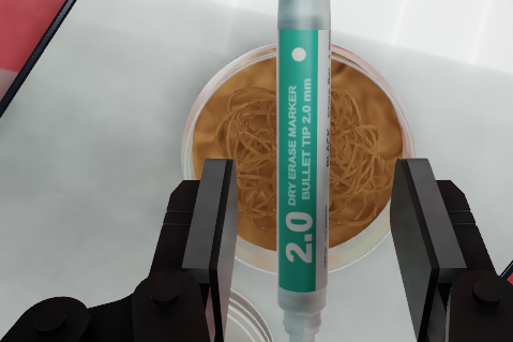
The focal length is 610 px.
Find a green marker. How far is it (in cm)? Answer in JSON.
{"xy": [303, 187], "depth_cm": 18.1}
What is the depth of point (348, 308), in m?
0.276
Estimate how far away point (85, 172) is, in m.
0.265
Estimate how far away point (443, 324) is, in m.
0.110
